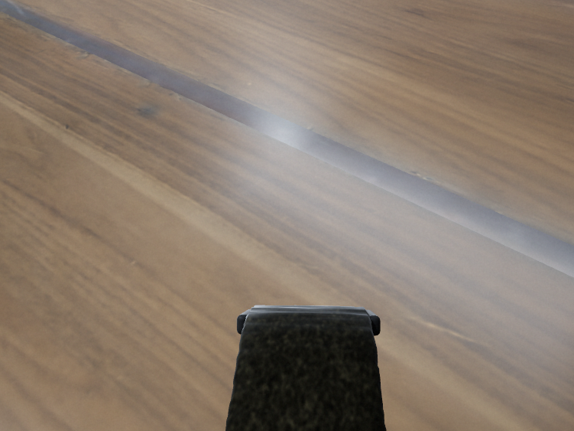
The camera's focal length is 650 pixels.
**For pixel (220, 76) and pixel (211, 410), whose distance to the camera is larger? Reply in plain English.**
Pixel (220, 76) is more distant.

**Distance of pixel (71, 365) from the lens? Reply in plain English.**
Its depth is about 250 mm.

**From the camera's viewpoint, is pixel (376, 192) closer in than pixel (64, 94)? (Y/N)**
Y

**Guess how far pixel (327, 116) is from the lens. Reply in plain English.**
Somewhere near 373 mm.

